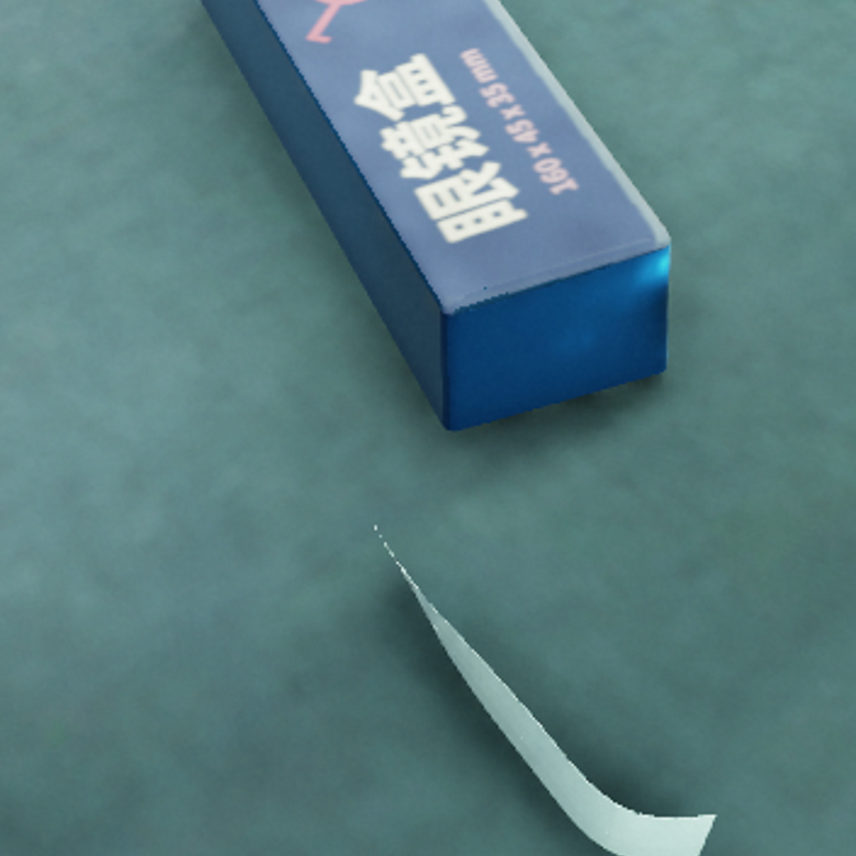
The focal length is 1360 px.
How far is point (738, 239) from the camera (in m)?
0.284
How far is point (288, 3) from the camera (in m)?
0.285
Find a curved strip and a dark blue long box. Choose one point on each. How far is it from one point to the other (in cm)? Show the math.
Curved strip: at (594, 808), depth ≈ 20.6 cm
Dark blue long box: at (533, 271), depth ≈ 23.5 cm
Difference in the image plane ≈ 8.7 cm
Depth difference = 23.5 − 20.6 = 2.9 cm
Distance = √(difference in the image plane² + depth difference²) = √(8.7² + 2.9²) = 9.2 cm
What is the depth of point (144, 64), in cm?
33.7
